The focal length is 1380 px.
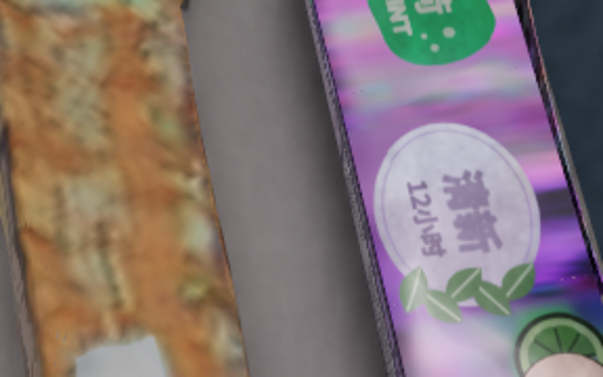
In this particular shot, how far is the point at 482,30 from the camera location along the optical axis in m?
0.38

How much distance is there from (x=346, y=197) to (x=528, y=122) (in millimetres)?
62

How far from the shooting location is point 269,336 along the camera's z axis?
0.39m

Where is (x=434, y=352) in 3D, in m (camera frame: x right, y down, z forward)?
(0.033, 0.041, 0.346)

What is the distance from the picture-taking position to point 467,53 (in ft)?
1.24

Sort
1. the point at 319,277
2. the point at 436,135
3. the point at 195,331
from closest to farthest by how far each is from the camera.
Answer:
the point at 195,331 → the point at 436,135 → the point at 319,277

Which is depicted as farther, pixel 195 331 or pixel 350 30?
pixel 350 30

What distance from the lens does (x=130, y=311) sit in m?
0.35

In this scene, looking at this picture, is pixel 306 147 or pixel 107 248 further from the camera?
pixel 306 147

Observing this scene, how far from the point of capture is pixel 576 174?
416 millimetres

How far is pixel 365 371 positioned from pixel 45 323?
0.09 meters

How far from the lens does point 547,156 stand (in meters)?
0.37

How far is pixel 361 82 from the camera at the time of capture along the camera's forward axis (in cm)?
37.3

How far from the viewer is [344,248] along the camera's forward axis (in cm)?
40.0

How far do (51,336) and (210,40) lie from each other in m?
0.12

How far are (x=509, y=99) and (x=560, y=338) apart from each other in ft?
0.22

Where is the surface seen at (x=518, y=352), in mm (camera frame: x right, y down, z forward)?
(54, 41, 348)
